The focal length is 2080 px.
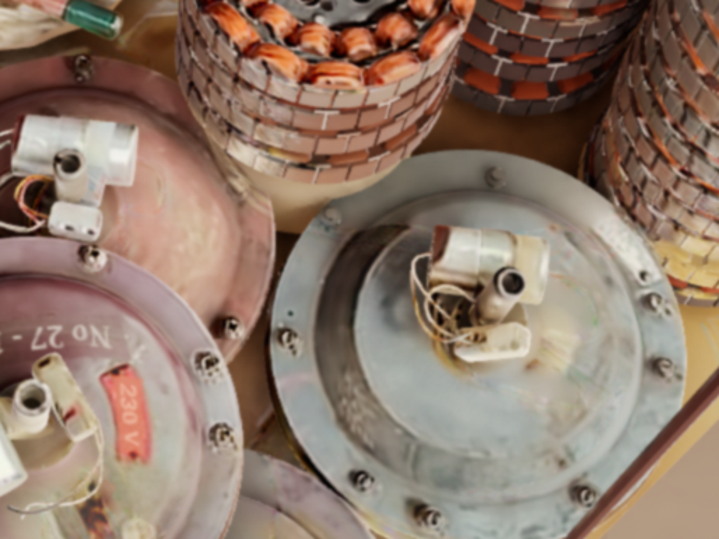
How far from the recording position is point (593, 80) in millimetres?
1024

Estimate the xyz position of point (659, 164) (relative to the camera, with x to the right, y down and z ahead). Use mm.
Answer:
(132, -46, 921)

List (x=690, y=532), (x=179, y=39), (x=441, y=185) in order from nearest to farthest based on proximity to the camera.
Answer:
(x=179, y=39) < (x=441, y=185) < (x=690, y=532)

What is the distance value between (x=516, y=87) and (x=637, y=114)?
10.3cm

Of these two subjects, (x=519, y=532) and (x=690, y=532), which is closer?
(x=519, y=532)

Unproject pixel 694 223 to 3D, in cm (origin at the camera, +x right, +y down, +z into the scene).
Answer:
(15.1, -2.1, 94.2)

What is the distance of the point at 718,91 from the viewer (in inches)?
33.33

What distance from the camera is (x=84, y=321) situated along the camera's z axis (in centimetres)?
86.3

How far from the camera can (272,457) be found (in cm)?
92.4

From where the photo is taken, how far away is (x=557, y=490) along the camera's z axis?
3.038 ft

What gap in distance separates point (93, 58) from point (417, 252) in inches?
7.08

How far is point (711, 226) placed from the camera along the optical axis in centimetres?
93.8

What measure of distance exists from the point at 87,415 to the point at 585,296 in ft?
0.82

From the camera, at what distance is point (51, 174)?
90.0cm

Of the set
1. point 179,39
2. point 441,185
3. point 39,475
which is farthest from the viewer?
point 441,185

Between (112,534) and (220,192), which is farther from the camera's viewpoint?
(220,192)

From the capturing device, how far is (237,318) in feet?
3.07

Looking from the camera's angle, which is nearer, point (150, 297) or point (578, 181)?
point (150, 297)

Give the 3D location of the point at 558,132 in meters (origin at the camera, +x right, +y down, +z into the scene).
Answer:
(0.099, -0.068, 1.036)

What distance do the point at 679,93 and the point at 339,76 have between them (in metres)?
0.15

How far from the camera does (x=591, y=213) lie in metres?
0.97

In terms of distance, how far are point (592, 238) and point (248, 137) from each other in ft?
0.58

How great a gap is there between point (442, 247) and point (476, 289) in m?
0.02
